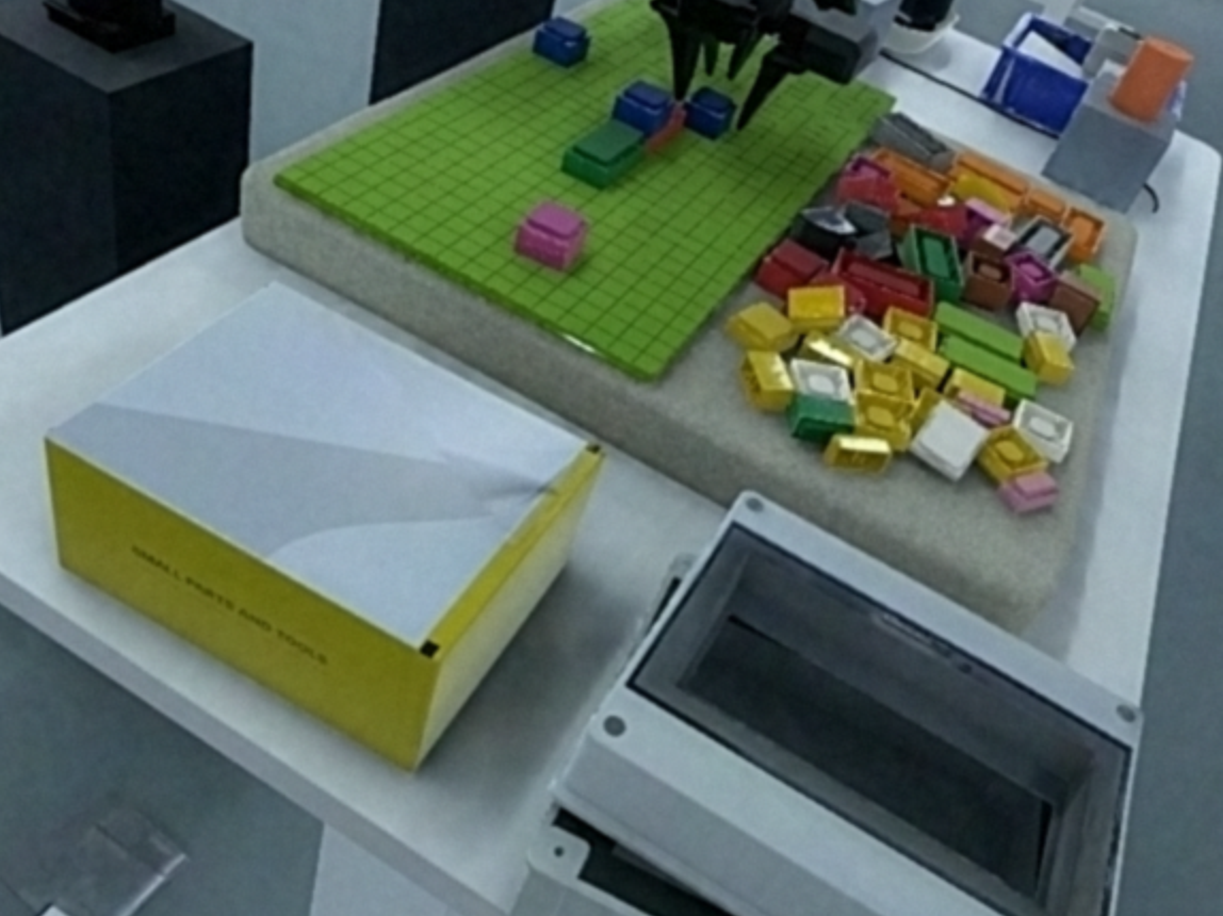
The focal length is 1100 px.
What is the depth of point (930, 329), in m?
0.702
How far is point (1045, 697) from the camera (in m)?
0.438
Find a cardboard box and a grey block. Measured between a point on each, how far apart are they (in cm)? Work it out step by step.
Cardboard box: pixel (290, 503), depth: about 43.5 cm
Grey block: pixel (1128, 150), depth: about 103.9 cm
Offset across the image: about 64.9 cm
Depth offset = 103.9 - 43.5 = 60.4 cm
Distance = sqrt(offset across the image^2 + depth offset^2) = sqrt(64.9^2 + 60.4^2) = 88.7 cm
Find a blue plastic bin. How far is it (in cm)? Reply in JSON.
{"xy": [1053, 101], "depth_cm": 116.5}
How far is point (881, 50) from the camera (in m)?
1.225
